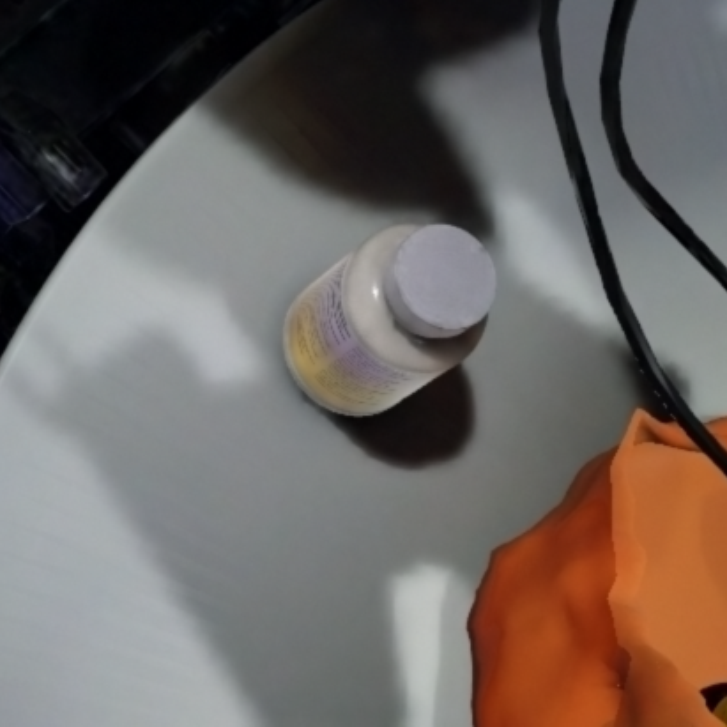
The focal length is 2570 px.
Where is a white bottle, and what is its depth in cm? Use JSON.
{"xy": [359, 356], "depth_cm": 93.0}
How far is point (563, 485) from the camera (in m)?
1.021
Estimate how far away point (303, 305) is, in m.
0.965
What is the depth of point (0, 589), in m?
0.907
